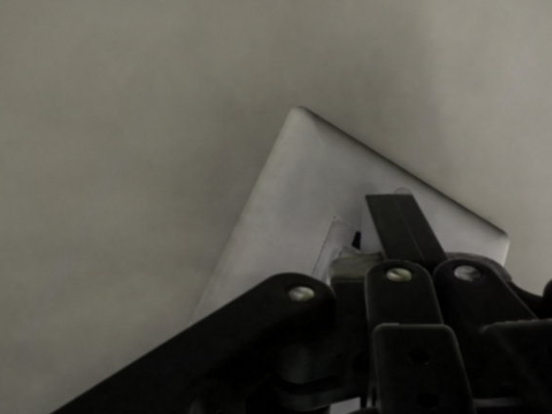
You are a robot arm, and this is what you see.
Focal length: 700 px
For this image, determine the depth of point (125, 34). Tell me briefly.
That's 18.2 centimetres.

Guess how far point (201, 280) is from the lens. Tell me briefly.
Somewhere near 17.0 centimetres.

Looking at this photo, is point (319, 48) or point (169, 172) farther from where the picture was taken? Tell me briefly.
Point (319, 48) is farther.

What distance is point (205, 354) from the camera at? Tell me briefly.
Approximately 10.5 centimetres.

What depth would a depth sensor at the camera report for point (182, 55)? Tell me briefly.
I'd say 18.7 centimetres.

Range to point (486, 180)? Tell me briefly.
Somewhere near 21.4 centimetres.

